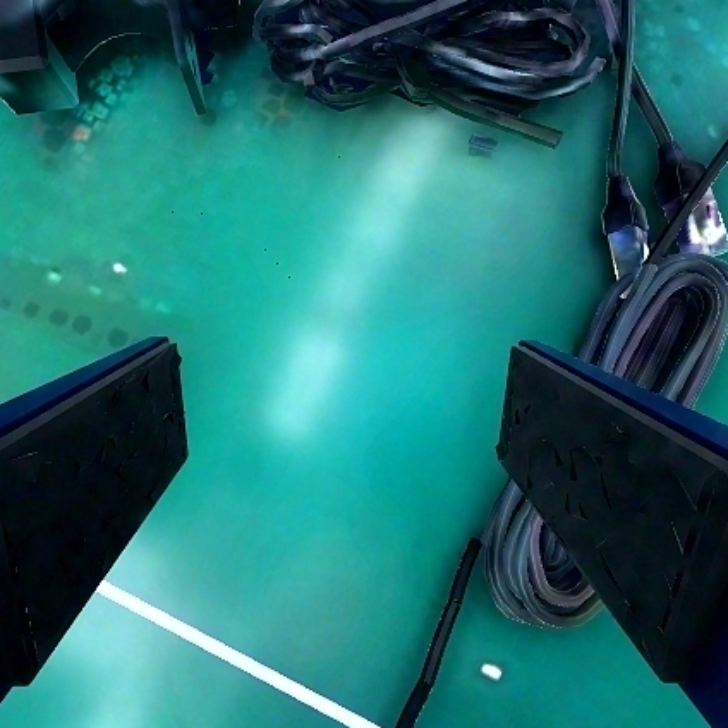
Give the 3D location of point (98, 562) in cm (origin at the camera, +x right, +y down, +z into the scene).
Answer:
(-3.5, 2.6, 5.5)

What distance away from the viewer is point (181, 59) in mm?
120

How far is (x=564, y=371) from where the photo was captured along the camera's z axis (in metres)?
0.070

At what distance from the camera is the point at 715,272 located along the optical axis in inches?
5.16

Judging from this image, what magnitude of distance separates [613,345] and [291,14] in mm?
147

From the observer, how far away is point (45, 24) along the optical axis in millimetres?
119

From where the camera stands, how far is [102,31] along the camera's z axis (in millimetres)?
133

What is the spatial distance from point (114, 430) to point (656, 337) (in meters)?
0.149

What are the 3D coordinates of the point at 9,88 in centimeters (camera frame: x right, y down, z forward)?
(-10.2, -7.9, 12.1)

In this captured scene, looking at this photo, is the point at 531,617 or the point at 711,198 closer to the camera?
the point at 531,617

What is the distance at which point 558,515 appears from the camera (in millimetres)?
68

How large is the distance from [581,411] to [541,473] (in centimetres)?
1.6

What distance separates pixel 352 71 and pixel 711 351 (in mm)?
135

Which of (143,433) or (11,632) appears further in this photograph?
(143,433)

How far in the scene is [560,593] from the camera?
0.119 meters

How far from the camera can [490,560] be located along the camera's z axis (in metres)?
0.125

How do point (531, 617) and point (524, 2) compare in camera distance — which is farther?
point (524, 2)
